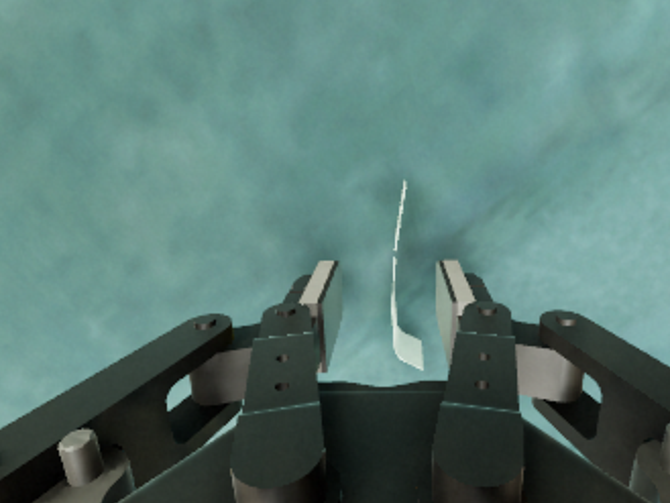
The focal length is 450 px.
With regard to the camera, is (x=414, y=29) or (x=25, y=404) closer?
(x=414, y=29)

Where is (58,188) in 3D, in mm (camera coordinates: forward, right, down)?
(172, -94, -22)

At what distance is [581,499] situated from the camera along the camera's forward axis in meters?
0.06

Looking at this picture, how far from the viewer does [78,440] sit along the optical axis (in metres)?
0.08

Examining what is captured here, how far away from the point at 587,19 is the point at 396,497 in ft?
0.46

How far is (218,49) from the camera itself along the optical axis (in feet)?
0.48

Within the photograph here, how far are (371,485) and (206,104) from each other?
12.9 centimetres

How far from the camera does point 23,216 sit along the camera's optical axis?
0.18 metres

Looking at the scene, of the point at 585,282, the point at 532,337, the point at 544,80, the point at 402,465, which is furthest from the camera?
the point at 585,282

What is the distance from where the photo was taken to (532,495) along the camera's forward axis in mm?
60

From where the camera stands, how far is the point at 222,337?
0.11 m

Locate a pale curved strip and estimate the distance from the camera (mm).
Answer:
[410, 351], 163 mm

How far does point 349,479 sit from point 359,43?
0.403 ft

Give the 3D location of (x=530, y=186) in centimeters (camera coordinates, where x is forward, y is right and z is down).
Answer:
(14.7, 6.7, -2.2)

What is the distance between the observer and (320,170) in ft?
0.51

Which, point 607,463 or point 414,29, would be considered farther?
point 414,29

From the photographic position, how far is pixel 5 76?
0.16m

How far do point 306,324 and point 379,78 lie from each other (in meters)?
0.08
